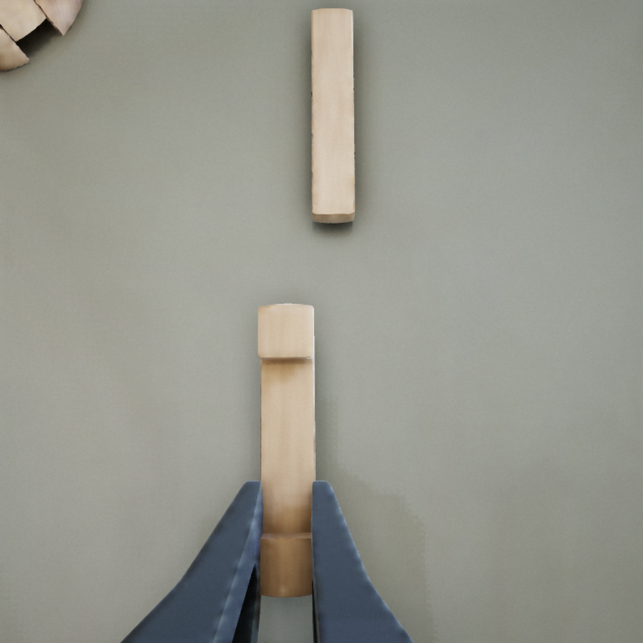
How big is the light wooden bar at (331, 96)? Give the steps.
Real size ≈ 5.9 cm
Endpoints: (331, 8), (333, 222)
Size in pixels = √((333 - 331)² + (222 - 8)²) = 214 px
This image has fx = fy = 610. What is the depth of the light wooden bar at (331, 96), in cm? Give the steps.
Depth = focal length · real size / size in pixels = 610 · 5.9 / 214 = 16.8 cm
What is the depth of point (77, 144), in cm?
17.4
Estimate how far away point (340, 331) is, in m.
0.166
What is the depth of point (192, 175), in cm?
17.3
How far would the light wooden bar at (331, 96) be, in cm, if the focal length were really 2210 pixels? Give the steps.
Depth = focal length · real size / size in pixels = 2210 · 5.9 / 214 = 60.9 cm
